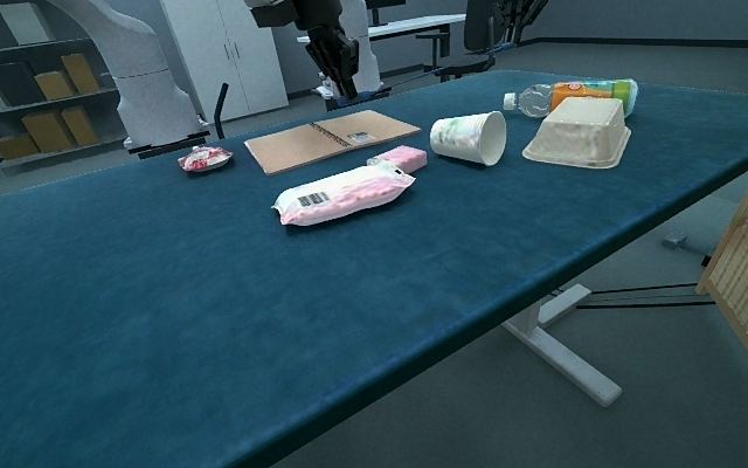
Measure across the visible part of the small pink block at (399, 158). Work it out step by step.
True span ~ 7.2 cm
Edges: (379, 154), (426, 164)
Span in pixels = sqrt((426 - 379)**2 + (164 - 154)**2) = 48 px
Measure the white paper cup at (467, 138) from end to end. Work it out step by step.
True span ~ 11.1 cm
Edges: (430, 138), (506, 138)
Span in pixels = 506 - 430 = 76 px
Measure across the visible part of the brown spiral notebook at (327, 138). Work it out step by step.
True span ~ 29.2 cm
Edges: (254, 159), (396, 120)
Span in pixels = sqrt((396 - 254)**2 + (159 - 120)**2) = 147 px
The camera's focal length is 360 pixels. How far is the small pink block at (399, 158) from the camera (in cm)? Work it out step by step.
Depth = focal length * true span / span in pixels = 360 * 7.2 / 48 = 54.0 cm
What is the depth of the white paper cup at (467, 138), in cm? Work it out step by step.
Depth = focal length * true span / span in pixels = 360 * 11.1 / 76 = 52.6 cm
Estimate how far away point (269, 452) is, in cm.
22.4
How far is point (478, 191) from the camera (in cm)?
45.4
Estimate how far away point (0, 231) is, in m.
0.516
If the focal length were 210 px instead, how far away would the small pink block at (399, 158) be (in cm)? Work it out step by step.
Depth = focal length * true span / span in pixels = 210 * 7.2 / 48 = 31.5 cm
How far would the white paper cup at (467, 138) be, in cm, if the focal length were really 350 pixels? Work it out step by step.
Depth = focal length * true span / span in pixels = 350 * 11.1 / 76 = 51.1 cm
